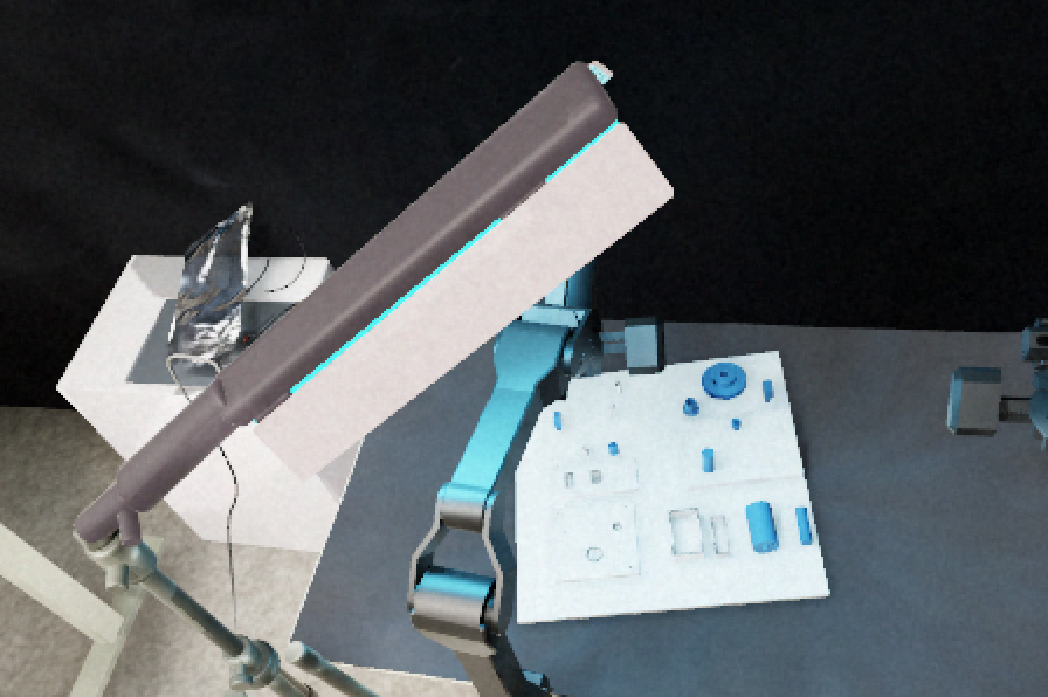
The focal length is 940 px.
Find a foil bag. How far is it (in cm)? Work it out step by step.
Location: (207, 263)
Edges: (182, 272), (247, 285)
Apparent size = sqrt((247 - 182)^2 + (285 - 272)^2) = 66 px
True size: about 13.3 cm
Depth = focal length * true size / apparent size = 940 * 13.3 / 66 = 189.4 cm
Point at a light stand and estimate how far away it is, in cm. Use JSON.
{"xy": [541, 197], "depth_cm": 61.8}
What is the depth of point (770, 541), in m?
1.152
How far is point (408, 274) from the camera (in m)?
0.651
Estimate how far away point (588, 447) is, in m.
1.295
